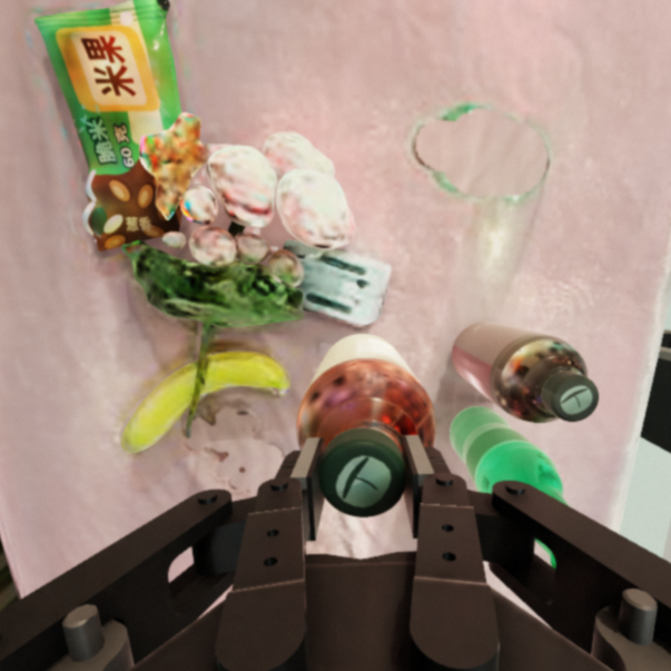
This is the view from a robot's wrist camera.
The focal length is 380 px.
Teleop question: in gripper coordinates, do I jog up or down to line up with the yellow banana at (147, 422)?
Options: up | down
down
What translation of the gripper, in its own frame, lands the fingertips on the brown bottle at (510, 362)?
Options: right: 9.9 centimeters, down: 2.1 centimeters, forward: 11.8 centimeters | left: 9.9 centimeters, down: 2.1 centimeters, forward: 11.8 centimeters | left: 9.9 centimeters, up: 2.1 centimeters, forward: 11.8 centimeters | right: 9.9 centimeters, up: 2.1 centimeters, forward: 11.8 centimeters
right: 9.9 centimeters, up: 2.1 centimeters, forward: 11.8 centimeters
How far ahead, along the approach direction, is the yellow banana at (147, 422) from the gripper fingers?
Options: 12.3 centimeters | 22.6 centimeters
22.6 centimeters
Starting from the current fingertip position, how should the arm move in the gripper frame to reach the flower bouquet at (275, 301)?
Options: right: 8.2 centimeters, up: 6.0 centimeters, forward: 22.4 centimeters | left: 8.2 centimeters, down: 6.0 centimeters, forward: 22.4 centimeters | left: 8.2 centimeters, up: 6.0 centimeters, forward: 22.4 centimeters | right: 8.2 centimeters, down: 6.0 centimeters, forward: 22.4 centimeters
left: 8.2 centimeters, up: 6.0 centimeters, forward: 22.4 centimeters
